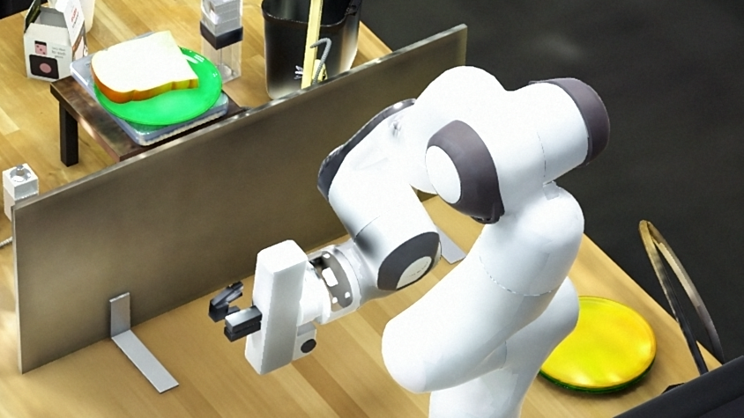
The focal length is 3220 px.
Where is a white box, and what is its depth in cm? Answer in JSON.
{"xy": [48, 31], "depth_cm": 470.2}
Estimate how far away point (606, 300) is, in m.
4.379
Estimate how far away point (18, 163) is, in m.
4.614
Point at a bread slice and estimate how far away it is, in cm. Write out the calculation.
Location: (147, 56)
Opposite edges: (93, 80), (185, 58)
Apparent size = sqrt((185 - 93)^2 + (80 - 58)^2) = 95 px
Actual size: about 13.3 cm
Distance = focal length * actual size / apparent size = 3220 * 13.3 / 95 = 450.8 cm
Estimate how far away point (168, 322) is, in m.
4.361
